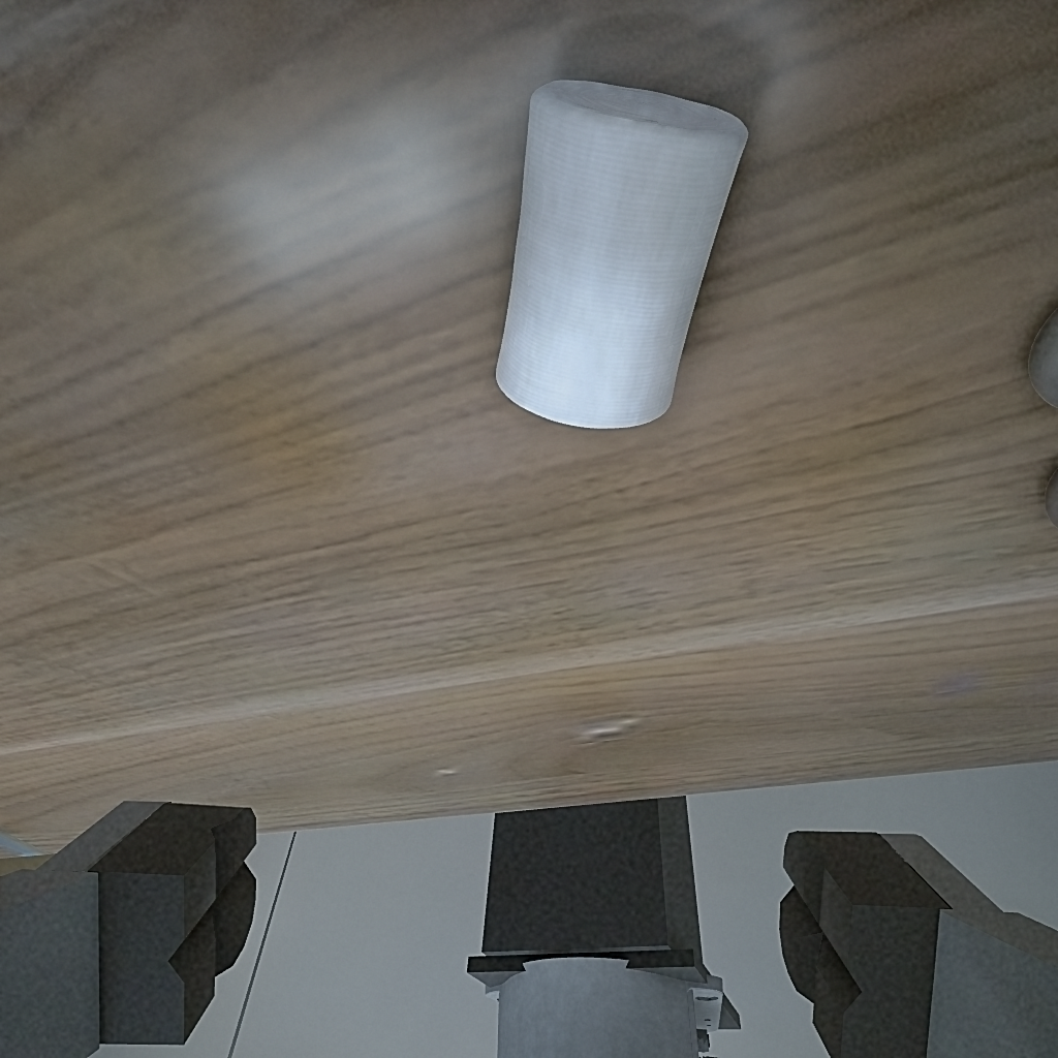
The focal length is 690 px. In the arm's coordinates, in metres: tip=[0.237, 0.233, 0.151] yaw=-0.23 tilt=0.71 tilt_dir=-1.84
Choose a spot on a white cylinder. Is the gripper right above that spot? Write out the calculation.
White cylinder: at (578, 356)
Going straight down, the gripper lands at: (551, 391)
Gap right in the image: about 0.004 m
Gap up in the image: about 0.025 m
Image right, in the arm's axes = (cos(yaw), sin(yaw)) = (cos(-0.23), sin(-0.23)) = (0.974, -0.228)
Image up, in the arm's axes = (-sin(yaw), cos(yaw)) = (0.228, 0.974)
Move = gap right * image right + gap up * image up = 0.004 * (0.974, -0.228) + 0.025 * (0.228, 0.974) = (0.010, 0.023) m
Target = tip + move = (0.237, 0.233) + (0.010, 0.023) = (0.247, 0.256) m
Distance to move = sqrt(0.010^2 + 0.023^2) = 0.025 m
Lined up (within 0.02 m)? 0.025 >= 0.02, so no
